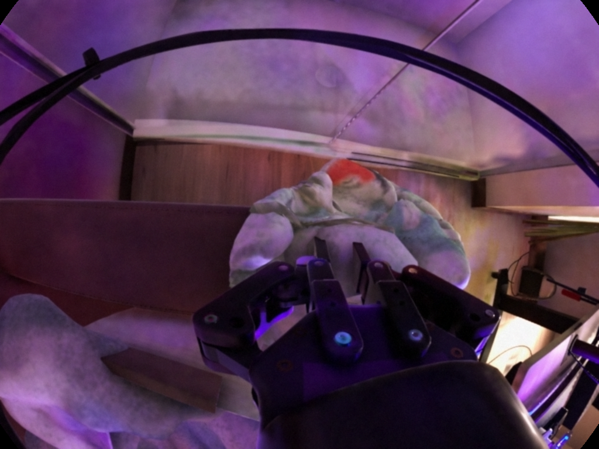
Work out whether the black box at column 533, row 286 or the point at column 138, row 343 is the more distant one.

Of the black box at column 533, row 286 and the point at column 138, row 343, the camera is farther from the black box at column 533, row 286.

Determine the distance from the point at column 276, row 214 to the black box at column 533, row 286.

Measured point to point, the point at column 276, row 214 and the black box at column 533, row 286 are 176 centimeters apart.

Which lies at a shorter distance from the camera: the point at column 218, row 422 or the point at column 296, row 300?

Measured from the camera, the closer of the point at column 218, row 422 and the point at column 296, row 300 is the point at column 296, row 300.

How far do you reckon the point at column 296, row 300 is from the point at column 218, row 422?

The estimated distance from the point at column 218, row 422 to the point at column 296, row 300 is 17 centimeters.

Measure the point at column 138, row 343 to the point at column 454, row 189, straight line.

The real-world distance between the point at column 138, row 343 and the point at column 454, row 189 is approximately 124 centimeters.

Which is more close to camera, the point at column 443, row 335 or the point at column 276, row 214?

Comparing the point at column 443, row 335 with the point at column 276, row 214, the nearer to the camera is the point at column 443, row 335.

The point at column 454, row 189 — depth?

The z-distance from the camera to the point at column 454, row 189 is 101 centimeters.

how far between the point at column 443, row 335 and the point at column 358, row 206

The point at column 358, row 206 lies at a distance from the point at column 443, row 335 of about 17 centimeters.

